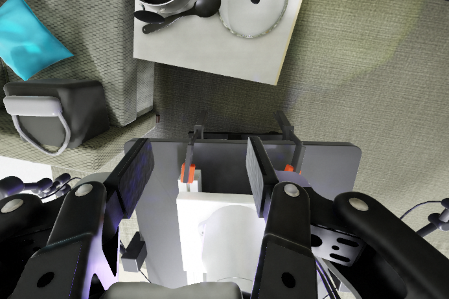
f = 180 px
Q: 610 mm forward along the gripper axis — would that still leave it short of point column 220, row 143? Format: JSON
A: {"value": false}
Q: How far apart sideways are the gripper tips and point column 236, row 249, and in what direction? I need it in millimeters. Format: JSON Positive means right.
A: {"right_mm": 46}
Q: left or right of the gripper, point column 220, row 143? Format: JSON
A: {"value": "right"}
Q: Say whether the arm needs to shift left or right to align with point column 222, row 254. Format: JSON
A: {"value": "right"}
